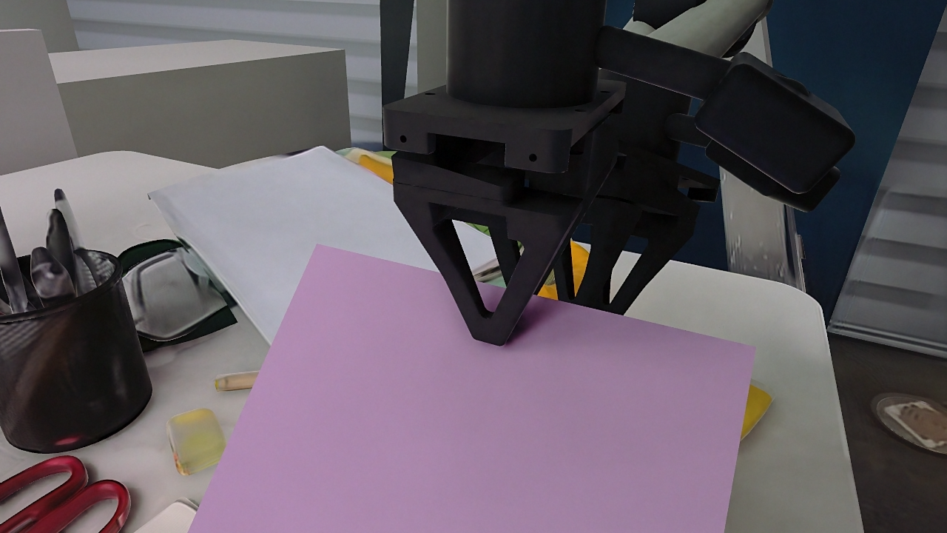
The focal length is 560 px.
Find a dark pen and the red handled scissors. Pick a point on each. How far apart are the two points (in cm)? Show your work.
Dark pen: at (46, 269), depth ≈ 29.0 cm
Red handled scissors: at (49, 505), depth ≈ 28.6 cm
Gap in the image plane ≈ 12.2 cm
Depth gap = 29.0 - 28.6 = 0.4 cm
Distance = √(gap in the image plane² + depth gap²) = √(12.2² + 0.4²) = 12.2 cm
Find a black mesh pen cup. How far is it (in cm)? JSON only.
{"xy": [45, 364], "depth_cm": 30.0}
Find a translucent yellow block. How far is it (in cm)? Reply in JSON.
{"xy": [186, 440], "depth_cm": 32.4}
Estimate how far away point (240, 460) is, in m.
0.252
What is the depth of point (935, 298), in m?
1.628
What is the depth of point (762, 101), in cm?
16.5
